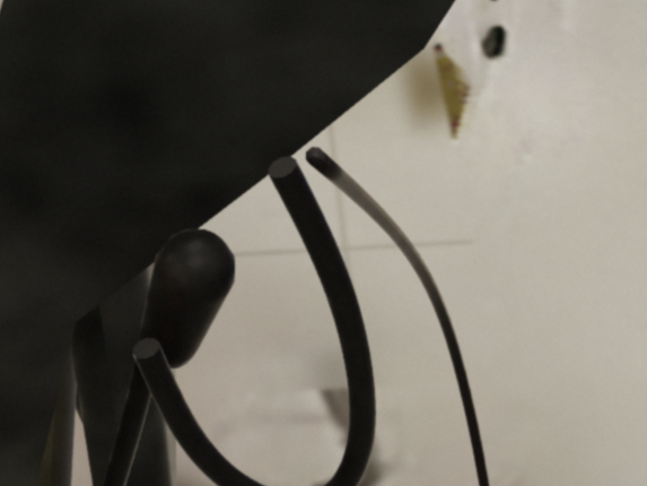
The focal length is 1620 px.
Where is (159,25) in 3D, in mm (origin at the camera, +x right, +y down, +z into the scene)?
(-34, -45, 333)

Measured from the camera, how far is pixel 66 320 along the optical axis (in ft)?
1.246

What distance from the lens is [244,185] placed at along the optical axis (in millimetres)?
369

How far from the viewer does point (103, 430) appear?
1.562 ft

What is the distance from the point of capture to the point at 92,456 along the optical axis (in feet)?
1.606

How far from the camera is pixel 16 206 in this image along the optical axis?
352mm

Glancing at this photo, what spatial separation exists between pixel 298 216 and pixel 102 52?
5.7 centimetres

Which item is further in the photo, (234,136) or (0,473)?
(0,473)

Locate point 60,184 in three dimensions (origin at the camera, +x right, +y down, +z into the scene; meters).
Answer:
(-0.057, -0.013, 0.353)

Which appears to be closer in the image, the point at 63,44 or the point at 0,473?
the point at 63,44

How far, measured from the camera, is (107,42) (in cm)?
33.3

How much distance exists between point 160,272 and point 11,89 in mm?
50

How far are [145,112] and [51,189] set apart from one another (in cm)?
2.7

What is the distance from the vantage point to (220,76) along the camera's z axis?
1.135 feet

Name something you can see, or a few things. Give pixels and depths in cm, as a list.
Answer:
- black cable (349, 333): 33.7 cm

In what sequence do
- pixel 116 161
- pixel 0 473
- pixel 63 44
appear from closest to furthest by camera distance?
1. pixel 63 44
2. pixel 116 161
3. pixel 0 473

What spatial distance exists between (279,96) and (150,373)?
0.066 m

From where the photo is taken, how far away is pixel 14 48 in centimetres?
32.7
